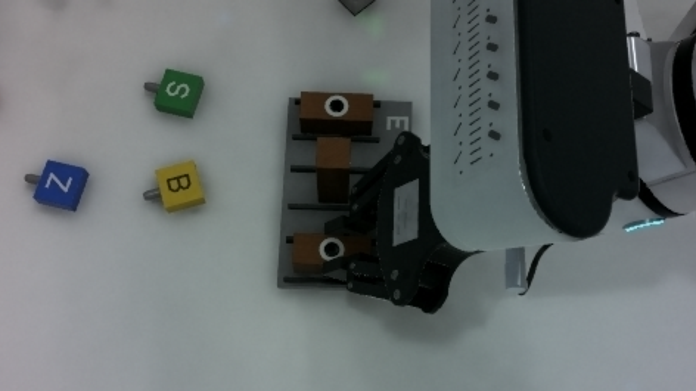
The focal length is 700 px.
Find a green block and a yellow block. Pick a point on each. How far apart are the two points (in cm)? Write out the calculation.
Green block: at (180, 96), depth ~ 44.1 cm
Yellow block: at (186, 194), depth ~ 42.3 cm
Offset in the image plane ~ 6.4 cm
Depth offset = 44.1 - 42.3 = 1.8 cm
Straight-line distance = sqrt(offset in the image plane**2 + depth offset**2) = sqrt(6.4**2 + 1.8**2) = 6.6 cm
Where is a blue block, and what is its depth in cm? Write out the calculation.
Location: (72, 179)
Edge pixels: (25, 176), (84, 191)
Apparent span = sqrt((84 - 25)**2 + (191 - 176)**2) = 61 px
True span ~ 3.6 cm
Distance = focal length * true span / apparent span = 700 * 3.6 / 61 = 41.3 cm
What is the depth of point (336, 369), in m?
0.404
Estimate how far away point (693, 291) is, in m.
0.417
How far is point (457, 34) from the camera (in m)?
0.199
